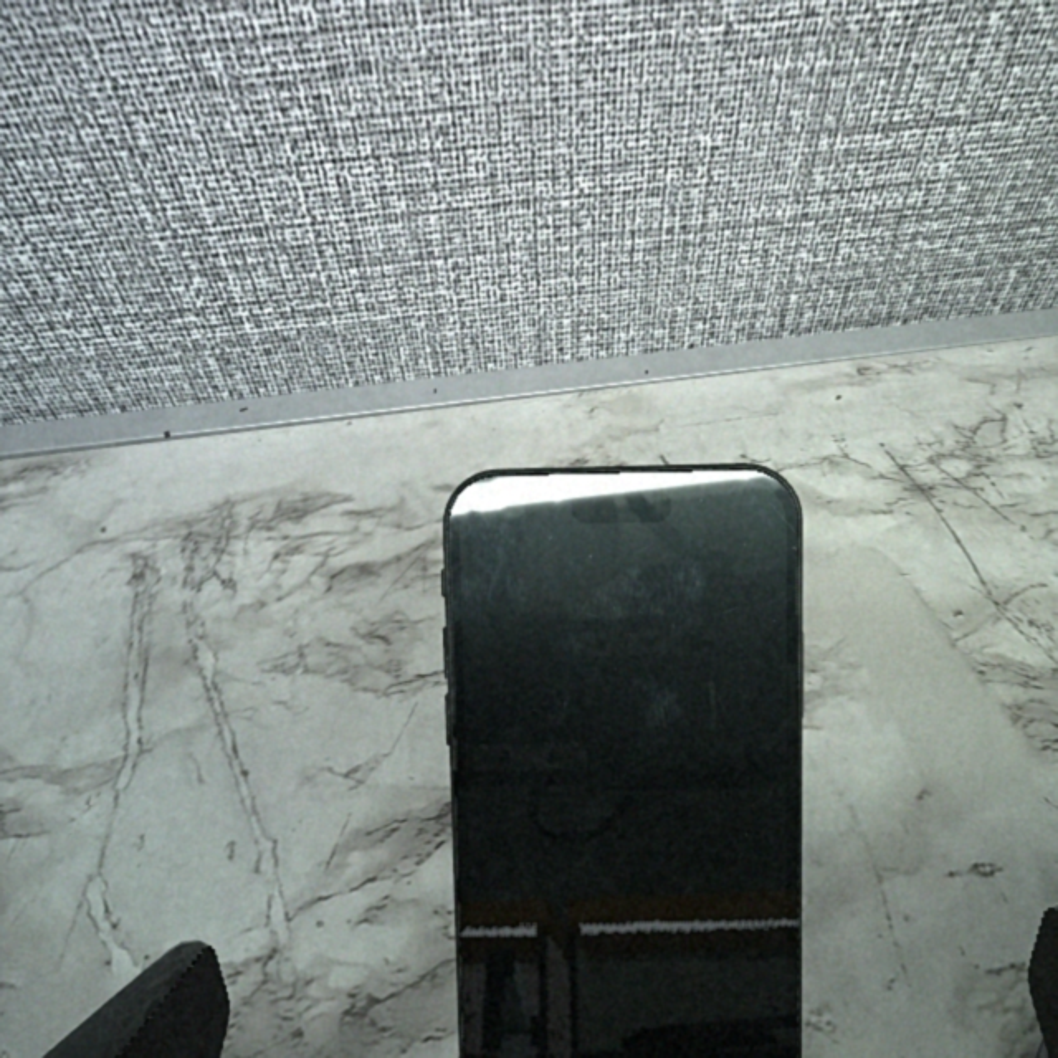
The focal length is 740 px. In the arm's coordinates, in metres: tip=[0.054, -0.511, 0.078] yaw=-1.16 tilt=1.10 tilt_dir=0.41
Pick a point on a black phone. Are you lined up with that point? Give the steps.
Black phone: pixel (683, 676)
Going straight down, the gripper lands at: (596, 1052)
Error right in the picture ≈ 0.020 m
Error up in the picture ≈ 0.056 m
Picture right, in the arm's axes = (cos(yaw), sin(yaw)) = (cos(-1.16), sin(-1.16)) = (0.399, -0.917)
Picture up, in the arm's axes = (-sin(yaw), cos(yaw)) = (0.917, 0.399)
Move = error right · picture right + error up · picture up = 0.020 · (0.399, -0.917) + 0.056 · (0.917, 0.399) = (0.059, 0.004) m
Goal = tip + move = (0.054, -0.511) + (0.059, 0.004) = (0.113, -0.507) m
Distance to move = √(0.059² + 0.004²) = 0.059 m
Lined up (within 0.02 m)? 0.059 ≥ 0.02, so no
